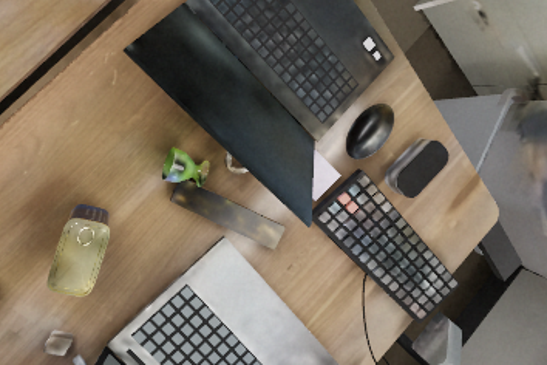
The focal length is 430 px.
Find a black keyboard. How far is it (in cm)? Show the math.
Position in the image: (416, 274)
Endpoints: (362, 270), (408, 224)
Apparent span = sqrt((408 - 362)^2 + (270 - 224)^2) = 65 px
Actual span: about 11.9 cm
Depth = focal length * actual span / apparent span = 430 * 11.9 / 65 = 78.7 cm
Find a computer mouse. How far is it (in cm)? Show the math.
Position in the image: (373, 119)
Endpoints: (347, 153), (392, 108)
Apparent span = sqrt((392 - 347)^2 + (153 - 108)^2) = 64 px
Actual span: about 11.0 cm
Depth = focal length * actual span / apparent span = 430 * 11.0 / 64 = 73.9 cm
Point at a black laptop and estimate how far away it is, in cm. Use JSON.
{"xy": [220, 61], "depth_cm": 60.7}
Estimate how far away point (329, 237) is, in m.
0.74
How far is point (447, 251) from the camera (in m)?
0.85
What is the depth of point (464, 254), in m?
0.87
